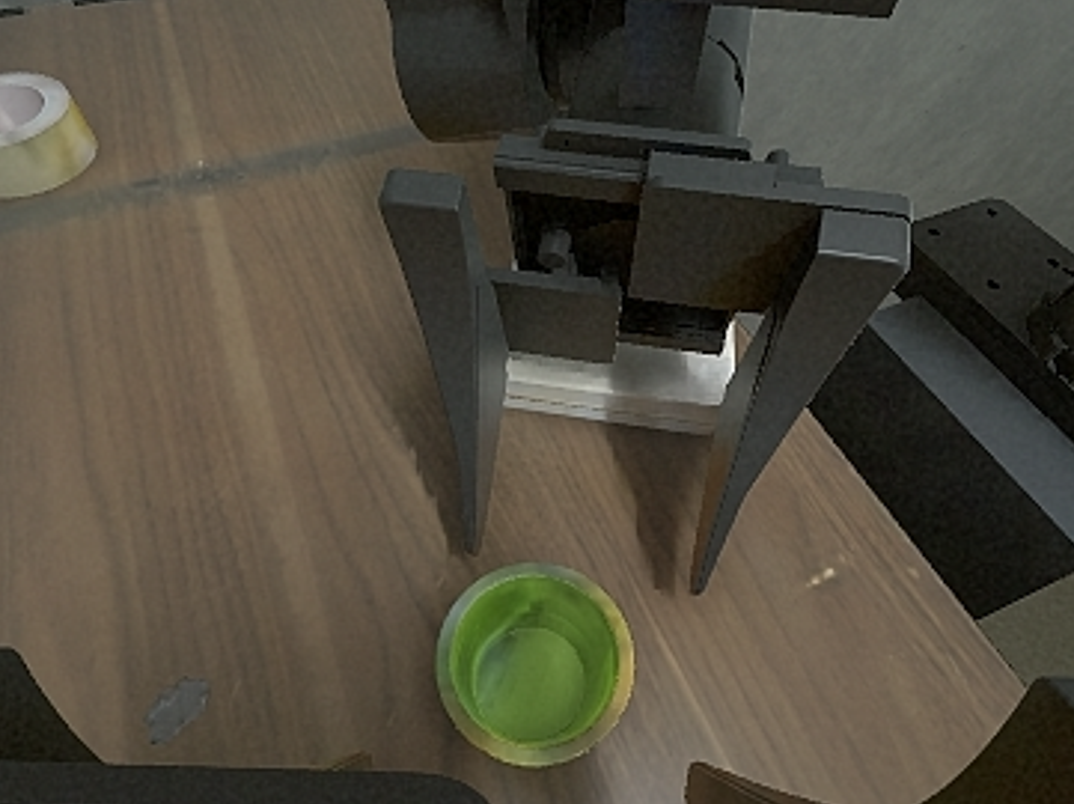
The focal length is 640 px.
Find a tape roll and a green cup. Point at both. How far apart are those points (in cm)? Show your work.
Tape roll: at (37, 126), depth ~ 32.1 cm
Green cup: at (513, 674), depth ~ 21.2 cm
Gap across the image ~ 33.7 cm
Depth gap = 32.1 - 21.2 = 10.9 cm
Straight-line distance = sqrt(gap across the image**2 + depth gap**2) = sqrt(33.7**2 + 10.9**2) = 35.4 cm
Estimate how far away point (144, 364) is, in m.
0.278
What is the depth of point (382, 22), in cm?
44.4
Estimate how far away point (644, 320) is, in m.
0.231
